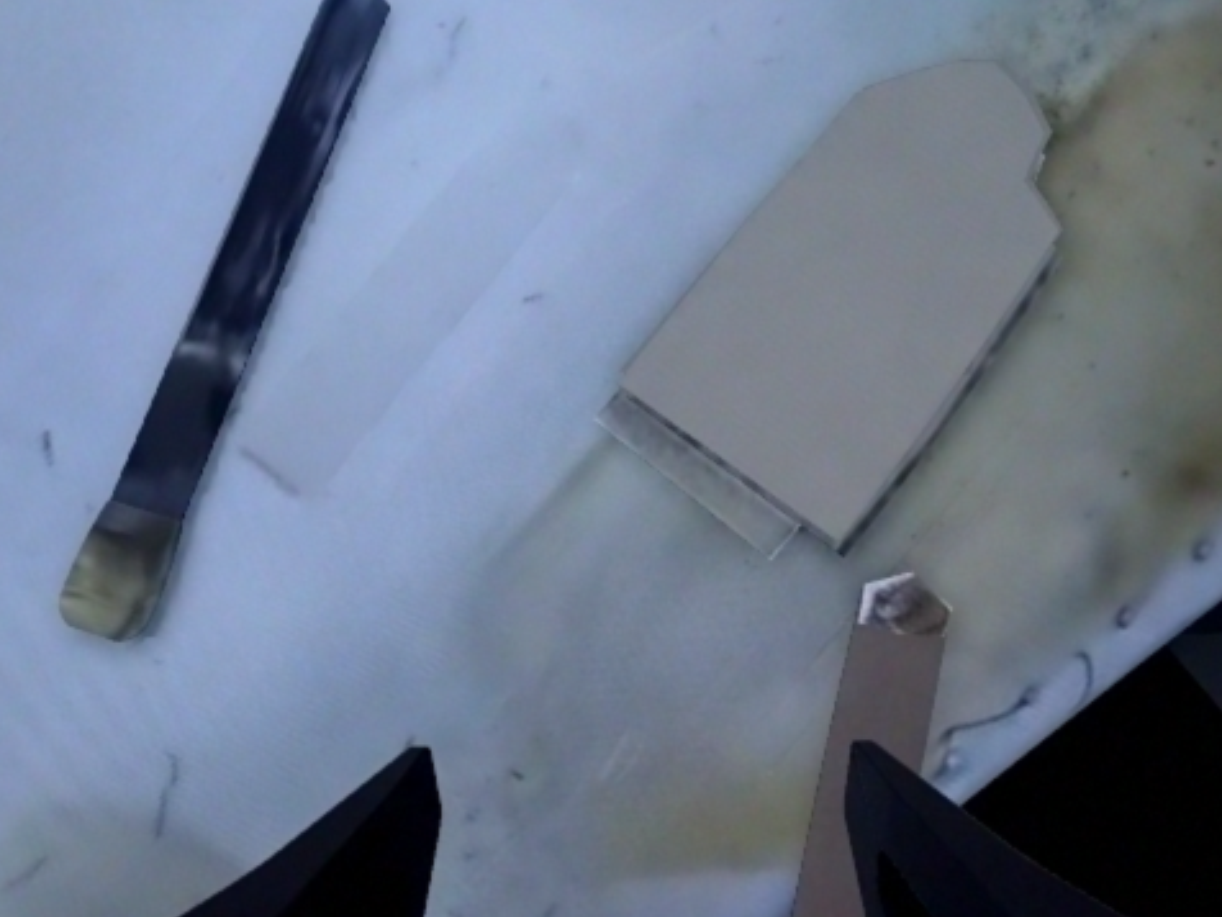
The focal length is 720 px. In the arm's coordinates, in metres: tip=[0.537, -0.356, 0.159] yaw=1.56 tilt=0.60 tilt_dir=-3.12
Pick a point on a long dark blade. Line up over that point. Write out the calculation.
Long dark blade: at (124, 594)
Going straight down, the gripper lands at: (651, 711)
Error right in the image ~ -0.149 m
Error up in the image ~ 0.035 m
Image right, in the arm's axes = (cos(yaw), sin(yaw)) = (cos(1.56), sin(1.56)) = (0.011, 1.000)
Image up, in the arm's axes = (-sin(yaw), cos(yaw)) = (-1.000, 0.011)
Move = error right * image right + error up * image up = -0.149 * (0.011, 1.000) + 0.035 * (-1.000, 0.011) = (-0.037, -0.149) m
Target = tip + move = (0.537, -0.356) + (-0.037, -0.149) = (0.500, -0.505) m
Distance to move = sqrt((-0.037)**2 + (-0.149)**2) = 0.154 m
Lined up before moving (within 0.02 m)? 0.154 >= 0.02, so no
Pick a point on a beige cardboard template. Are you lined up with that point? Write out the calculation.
Beige cardboard template: at (820, 378)
Going straight down, the gripper lands at: (651, 711)
Error right in the image ~ 0.050 m
Error up in the image ~ 0.092 m
Image right, in the arm's axes = (cos(yaw), sin(yaw)) = (cos(1.56), sin(1.56)) = (0.011, 1.000)
Image up, in the arm's axes = (-sin(yaw), cos(yaw)) = (-1.000, 0.011)
Move = error right * image right + error up * image up = 0.050 * (0.011, 1.000) + 0.092 * (-1.000, 0.011) = (-0.091, 0.051) m
Target = tip + move = (0.537, -0.356) + (-0.091, 0.051) = (0.446, -0.305) m
Distance to move = sqrt((-0.091)**2 + 0.051**2) = 0.104 m
Lined up (within 0.02 m)? 0.104 >= 0.02, so no
